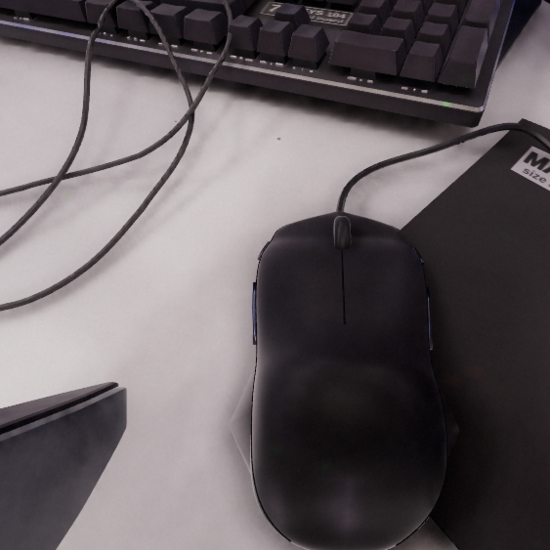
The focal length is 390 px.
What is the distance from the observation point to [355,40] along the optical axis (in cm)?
18.8

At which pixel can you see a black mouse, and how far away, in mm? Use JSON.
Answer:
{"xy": [341, 392], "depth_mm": 97}

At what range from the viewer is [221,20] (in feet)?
0.720

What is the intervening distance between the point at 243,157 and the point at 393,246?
0.107m

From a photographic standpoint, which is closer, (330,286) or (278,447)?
(278,447)

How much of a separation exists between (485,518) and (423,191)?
0.137 m

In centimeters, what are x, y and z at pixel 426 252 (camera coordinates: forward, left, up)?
(15.1, -6.1, 0.9)

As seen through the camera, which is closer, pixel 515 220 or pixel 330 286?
pixel 330 286

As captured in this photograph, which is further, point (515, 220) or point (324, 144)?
point (324, 144)

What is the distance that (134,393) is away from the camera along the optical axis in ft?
0.491

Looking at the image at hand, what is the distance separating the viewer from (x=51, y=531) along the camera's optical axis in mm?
60

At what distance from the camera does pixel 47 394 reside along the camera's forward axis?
0.153 metres

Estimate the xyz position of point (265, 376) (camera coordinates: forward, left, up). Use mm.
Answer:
(110, 2, -28)

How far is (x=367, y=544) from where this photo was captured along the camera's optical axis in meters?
0.106

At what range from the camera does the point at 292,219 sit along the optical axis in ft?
0.613

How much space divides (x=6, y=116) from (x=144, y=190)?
4.53 inches

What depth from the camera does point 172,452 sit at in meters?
0.137

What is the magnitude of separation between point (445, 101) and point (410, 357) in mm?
137
